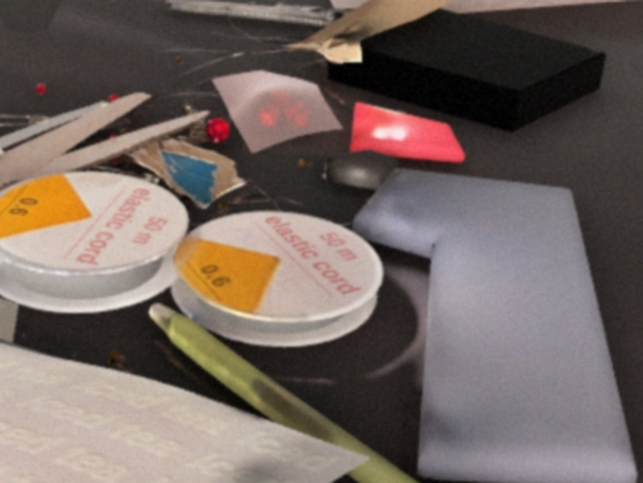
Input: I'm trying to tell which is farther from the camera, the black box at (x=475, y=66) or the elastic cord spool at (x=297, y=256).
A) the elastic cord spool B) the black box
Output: B
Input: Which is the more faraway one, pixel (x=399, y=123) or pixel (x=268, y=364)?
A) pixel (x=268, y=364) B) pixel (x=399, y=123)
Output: B
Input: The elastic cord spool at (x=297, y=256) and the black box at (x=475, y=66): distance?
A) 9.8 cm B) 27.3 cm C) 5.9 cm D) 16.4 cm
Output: D
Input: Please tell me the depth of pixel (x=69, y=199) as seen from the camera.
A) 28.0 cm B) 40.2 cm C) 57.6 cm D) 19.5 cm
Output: B
